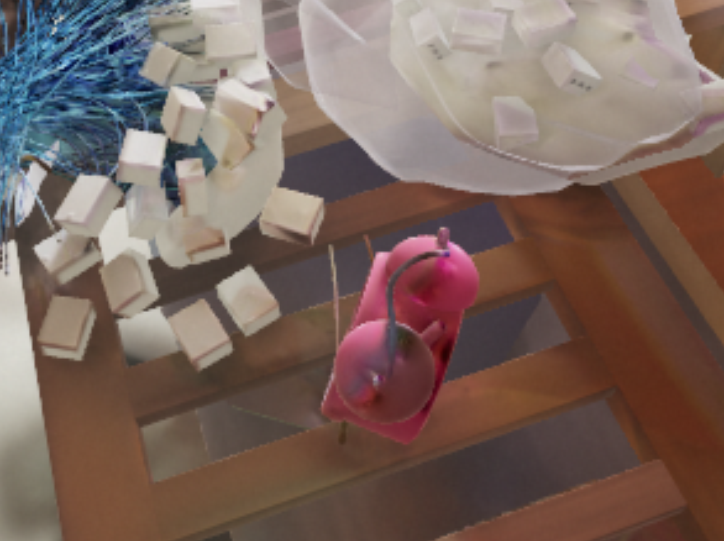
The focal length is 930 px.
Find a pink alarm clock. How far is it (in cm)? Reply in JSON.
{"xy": [379, 352], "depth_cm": 40.6}
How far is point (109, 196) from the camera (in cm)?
55.0
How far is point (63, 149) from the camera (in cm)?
63.2
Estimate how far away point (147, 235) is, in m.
0.578
